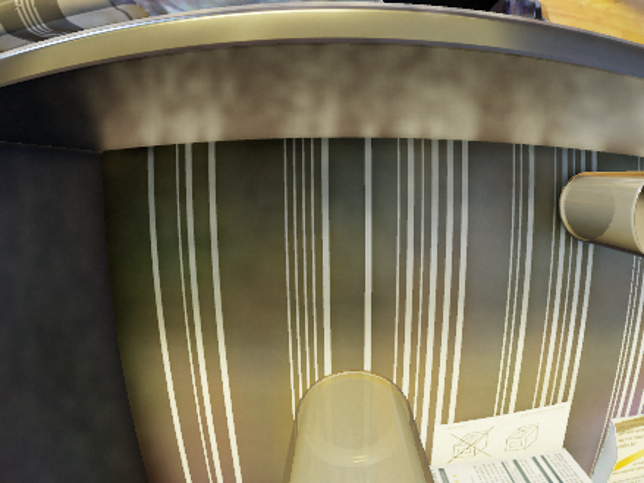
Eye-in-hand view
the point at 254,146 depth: 235 millimeters
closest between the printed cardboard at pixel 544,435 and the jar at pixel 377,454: the jar
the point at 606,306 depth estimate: 242 millimeters
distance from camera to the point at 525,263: 240 millimeters
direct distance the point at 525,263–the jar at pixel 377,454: 188 millimeters
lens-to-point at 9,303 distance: 150 millimeters
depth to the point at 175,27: 74 millimeters
